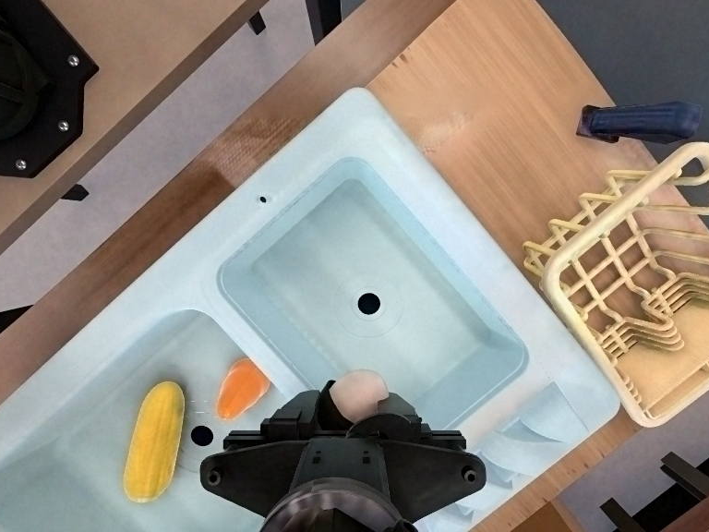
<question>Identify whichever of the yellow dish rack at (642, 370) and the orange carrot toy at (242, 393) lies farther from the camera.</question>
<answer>The yellow dish rack is further.</answer>
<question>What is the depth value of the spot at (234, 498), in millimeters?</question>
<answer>124mm from the camera.</answer>
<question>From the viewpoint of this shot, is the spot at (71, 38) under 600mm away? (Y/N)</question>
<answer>Y</answer>
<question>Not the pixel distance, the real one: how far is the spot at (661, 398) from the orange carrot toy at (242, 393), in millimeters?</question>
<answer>308mm</answer>
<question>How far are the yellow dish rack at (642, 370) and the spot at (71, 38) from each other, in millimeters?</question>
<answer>Around 539mm.</answer>
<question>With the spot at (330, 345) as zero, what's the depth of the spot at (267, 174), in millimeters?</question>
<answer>Close to -65mm.</answer>
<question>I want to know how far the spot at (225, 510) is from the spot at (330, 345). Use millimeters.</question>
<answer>Around 166mm.</answer>
